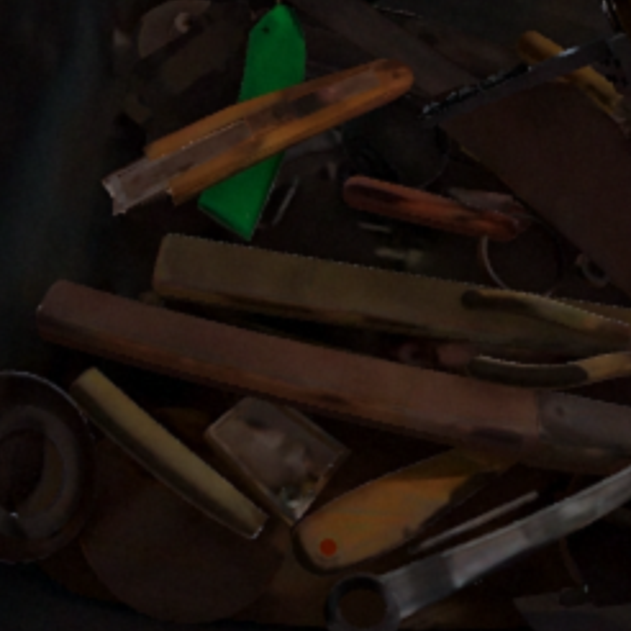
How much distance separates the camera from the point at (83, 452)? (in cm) 23.2 centimeters, roughly.
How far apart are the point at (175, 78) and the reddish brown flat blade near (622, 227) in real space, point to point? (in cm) The distance is about 24.8 centimeters.
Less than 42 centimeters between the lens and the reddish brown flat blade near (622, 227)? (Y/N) Y
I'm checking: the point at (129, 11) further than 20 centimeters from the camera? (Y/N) Y
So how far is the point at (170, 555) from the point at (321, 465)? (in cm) Close to 7.4 centimeters.
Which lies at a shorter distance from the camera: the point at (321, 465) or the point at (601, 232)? The point at (321, 465) is nearer the lens.
